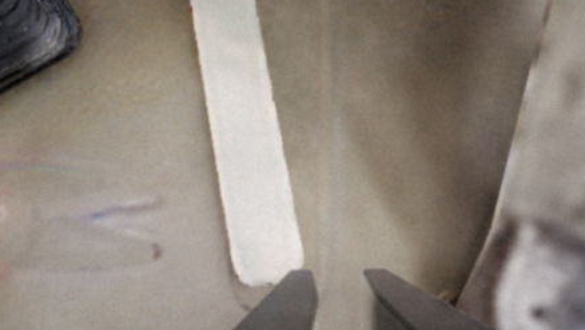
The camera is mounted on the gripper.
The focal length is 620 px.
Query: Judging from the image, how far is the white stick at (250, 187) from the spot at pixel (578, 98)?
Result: 8.0 centimeters.
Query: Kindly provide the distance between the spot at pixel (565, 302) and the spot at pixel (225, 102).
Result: 9.3 centimeters.
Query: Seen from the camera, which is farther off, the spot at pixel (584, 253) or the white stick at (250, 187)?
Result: The white stick at (250, 187).
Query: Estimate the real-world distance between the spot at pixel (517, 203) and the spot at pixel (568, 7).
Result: 4.0 centimeters.
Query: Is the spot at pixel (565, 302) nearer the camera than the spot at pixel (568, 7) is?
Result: No.
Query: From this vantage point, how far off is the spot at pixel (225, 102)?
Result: 16.4 centimeters.
